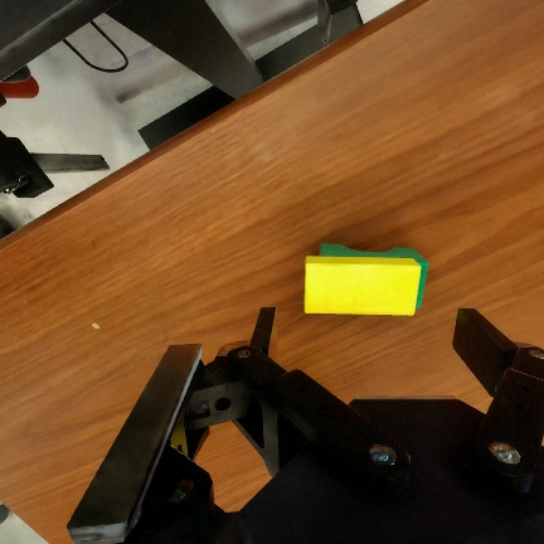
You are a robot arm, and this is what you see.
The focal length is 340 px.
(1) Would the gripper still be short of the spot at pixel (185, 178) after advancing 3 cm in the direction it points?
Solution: yes
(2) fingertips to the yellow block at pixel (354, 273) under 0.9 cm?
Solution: no
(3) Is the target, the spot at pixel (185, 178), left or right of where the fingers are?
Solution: left
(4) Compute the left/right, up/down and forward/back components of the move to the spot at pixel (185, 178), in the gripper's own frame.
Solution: left 10.1 cm, then up 6.3 cm, then forward 5.6 cm
